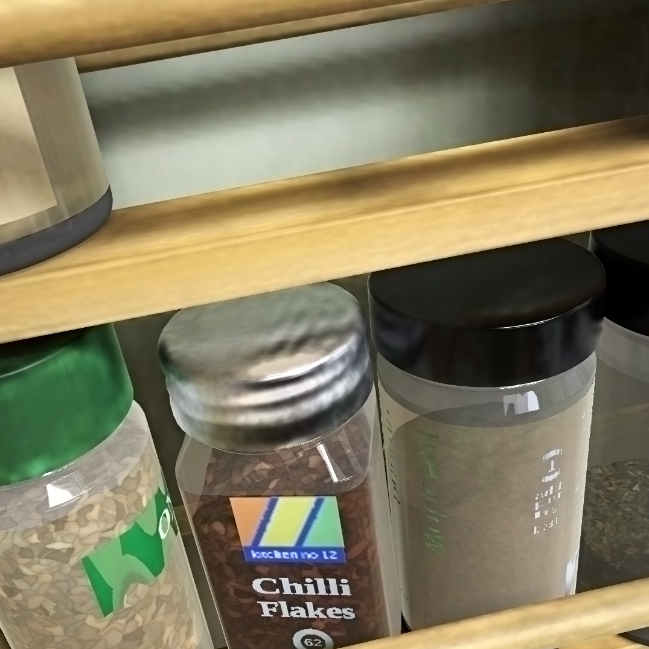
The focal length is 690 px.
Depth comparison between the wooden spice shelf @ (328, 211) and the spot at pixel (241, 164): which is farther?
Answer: The spot at pixel (241, 164)
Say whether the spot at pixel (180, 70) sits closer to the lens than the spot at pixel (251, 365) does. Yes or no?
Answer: No
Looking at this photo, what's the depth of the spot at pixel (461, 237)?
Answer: ~11.9cm
